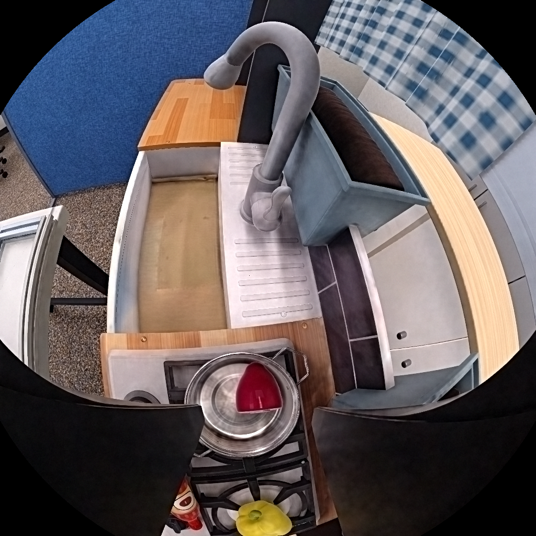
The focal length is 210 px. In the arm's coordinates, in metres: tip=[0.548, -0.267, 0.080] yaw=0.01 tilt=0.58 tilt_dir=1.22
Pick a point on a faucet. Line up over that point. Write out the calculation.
Faucet: pixel (306, 77)
Going straight down, the gripper lands at: (238, 385)
Error right in the image: about 0.023 m
Error up in the image: about 0.211 m
Image right, in the arm's axes = (cos(yaw), sin(yaw)) = (cos(0.01), sin(0.01)) = (1.000, 0.010)
Image up, in the arm's axes = (-sin(yaw), cos(yaw)) = (-0.010, 1.000)
Move = error right * image right + error up * image up = 0.023 * (1.000, 0.010) + 0.211 * (-0.010, 1.000) = (0.021, 0.211) m
Goal = tip + move = (0.548, -0.267) + (0.021, 0.211) = (0.569, -0.056) m
Distance to move = sqrt(0.021^2 + 0.211^2) = 0.212 m
Lined up before moving (within 0.02 m)? 0.212 >= 0.02, so no
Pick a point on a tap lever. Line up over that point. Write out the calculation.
Tap lever: pixel (265, 221)
Going straight down, the gripper lands at: (238, 385)
Error right in the image: about 0.023 m
Error up in the image: about 0.164 m
Image right, in the arm's axes = (cos(yaw), sin(yaw)) = (cos(0.01), sin(0.01)) = (1.000, 0.010)
Image up, in the arm's axes = (-sin(yaw), cos(yaw)) = (-0.010, 1.000)
Move = error right * image right + error up * image up = 0.023 * (1.000, 0.010) + 0.164 * (-0.010, 1.000) = (0.021, 0.164) m
Goal = tip + move = (0.548, -0.267) + (0.021, 0.164) = (0.569, -0.103) m
Distance to move = sqrt(0.021^2 + 0.164^2) = 0.165 m
Lined up before moving (within 0.02 m)? 0.165 >= 0.02, so no
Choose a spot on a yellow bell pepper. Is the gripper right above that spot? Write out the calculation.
Yellow bell pepper: pixel (252, 508)
Going straight down, the gripper lands at: (238, 385)
Error right in the image: about 0.013 m
Error up in the image: about -0.146 m
Image right, in the arm's axes = (cos(yaw), sin(yaw)) = (cos(0.01), sin(0.01)) = (1.000, 0.010)
Image up, in the arm's axes = (-sin(yaw), cos(yaw)) = (-0.010, 1.000)
Move = error right * image right + error up * image up = 0.013 * (1.000, 0.010) + (-0.146) * (-0.010, 1.000) = (0.014, -0.146) m
Goal = tip + move = (0.548, -0.267) + (0.014, -0.146) = (0.562, -0.413) m
Distance to move = sqrt(0.014^2 + (-0.146)^2) = 0.147 m
Lined up (within 0.02 m)? 0.147 >= 0.02, so no
